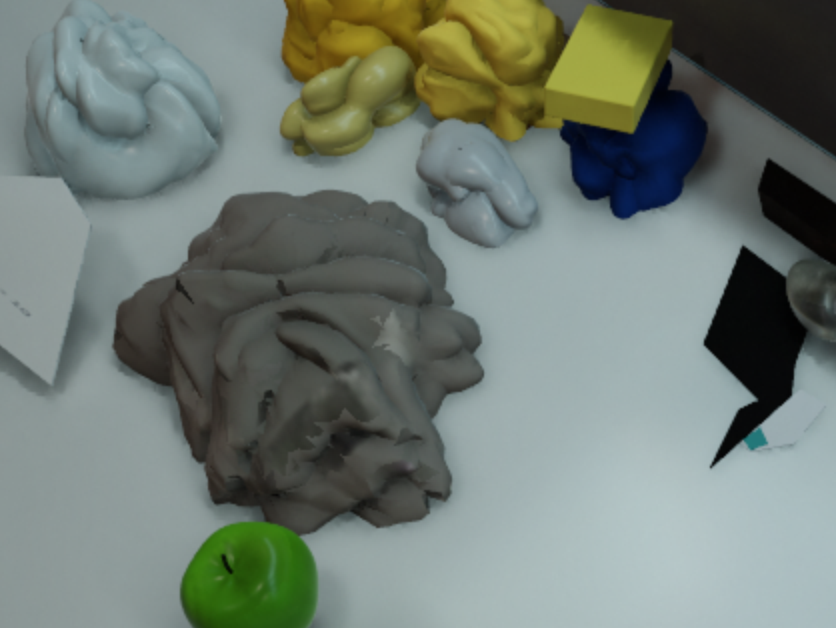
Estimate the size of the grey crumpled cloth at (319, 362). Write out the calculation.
Physical size ≈ 20.6 cm
Endpoints: (190, 448), (445, 279)
Size in the image = √((445 − 190)² + (448 − 279)²) = 306 px
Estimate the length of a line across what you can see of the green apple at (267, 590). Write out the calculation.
Physical size ≈ 7.9 cm
Endpoints: (180, 590), (317, 590)
Size in the image = 317 − 180 = 137 px
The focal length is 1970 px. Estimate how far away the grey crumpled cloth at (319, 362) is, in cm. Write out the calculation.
Distance from the camera = focal length × physical size / size in the image = 1970 × 20.6 / 306 = 132.6 cm
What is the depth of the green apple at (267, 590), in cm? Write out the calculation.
Distance from the camera = focal length × physical size / size in the image = 1970 × 7.9 / 137 = 113.6 cm
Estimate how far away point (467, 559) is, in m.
1.208
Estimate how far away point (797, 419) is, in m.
1.233
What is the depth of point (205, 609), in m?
1.142
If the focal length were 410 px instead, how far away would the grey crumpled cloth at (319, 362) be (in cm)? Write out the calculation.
Distance from the camera = focal length × physical size / size in the image = 410 × 20.6 / 306 = 27.6 cm
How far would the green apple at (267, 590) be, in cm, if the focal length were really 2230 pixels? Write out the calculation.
Distance from the camera = focal length × physical size / size in the image = 2230 × 7.9 / 137 = 128.6 cm
